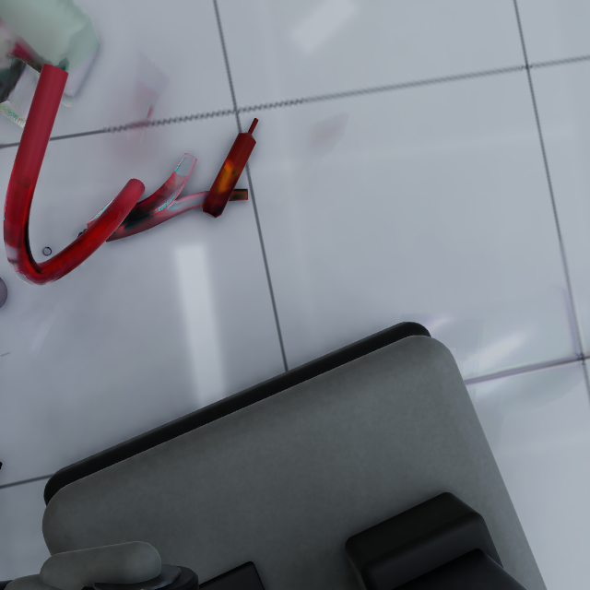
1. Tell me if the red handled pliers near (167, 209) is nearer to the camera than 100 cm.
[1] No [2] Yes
[2] Yes
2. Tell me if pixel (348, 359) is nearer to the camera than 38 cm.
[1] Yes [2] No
[2] No
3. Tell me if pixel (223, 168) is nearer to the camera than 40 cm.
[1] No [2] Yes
[1] No
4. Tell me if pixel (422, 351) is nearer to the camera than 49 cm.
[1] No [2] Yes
[1] No
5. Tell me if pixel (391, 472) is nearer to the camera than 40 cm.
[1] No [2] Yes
[1] No
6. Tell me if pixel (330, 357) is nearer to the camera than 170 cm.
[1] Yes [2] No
[1] Yes
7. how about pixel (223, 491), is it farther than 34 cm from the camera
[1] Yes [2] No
[1] Yes
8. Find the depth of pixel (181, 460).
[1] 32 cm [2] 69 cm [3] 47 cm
[2] 69 cm
